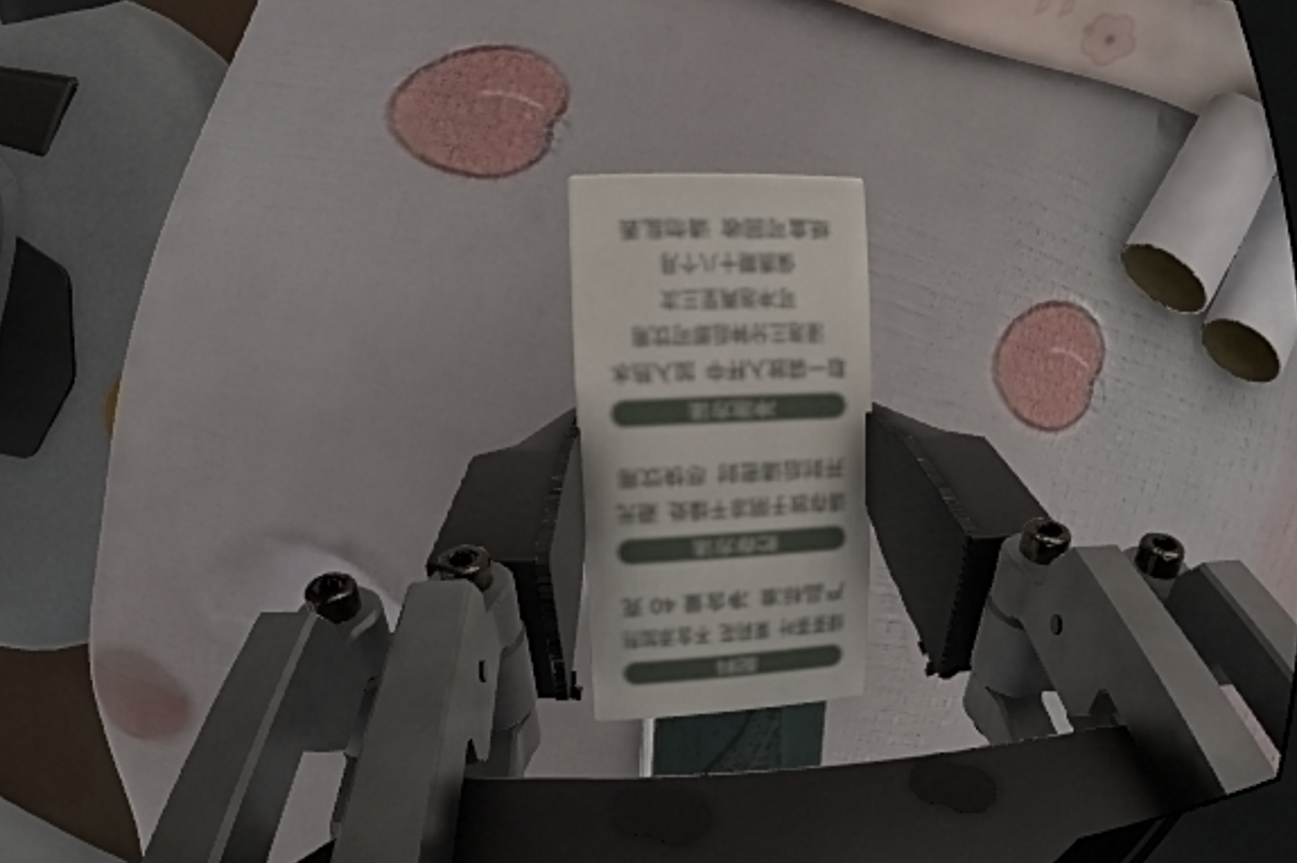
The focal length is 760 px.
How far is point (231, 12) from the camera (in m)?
0.60
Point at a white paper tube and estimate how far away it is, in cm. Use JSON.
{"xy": [1187, 245], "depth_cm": 24.0}
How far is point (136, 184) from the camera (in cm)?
38.9
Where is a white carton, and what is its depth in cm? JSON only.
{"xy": [767, 272], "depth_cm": 11.3}
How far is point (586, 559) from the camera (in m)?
0.12
